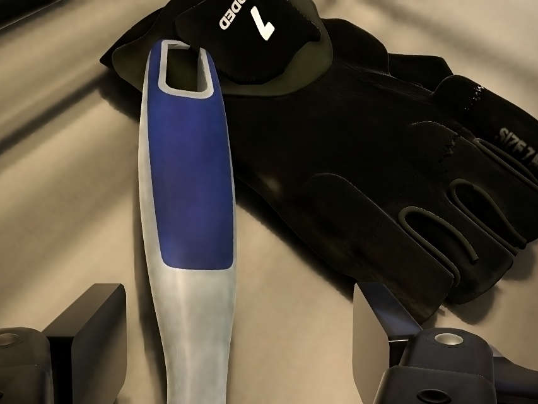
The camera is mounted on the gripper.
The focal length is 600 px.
Prompt: Calculate the tool-frame translation, excluding approach, that aligns the gripper with pixel [104, 94].
Response: 0.051 m left, then 0.058 m up

Prompt: Calculate the tool-frame translation, excluding approach, that aligns the gripper with pixel [15, 24].
Response: 0.088 m left, then 0.085 m up

Prompt: Calculate the tool-frame translation, excluding approach, that aligns the gripper with pixel [254, 20].
Response: 0.004 m right, then 0.085 m up

Prompt: Along the gripper's axis, how far is pixel [104, 94] ahead of the jaws?
Response: ~0.092 m

Prompt: how far away is pixel [15, 24] from the camera in this shot
Response: ~0.232 m

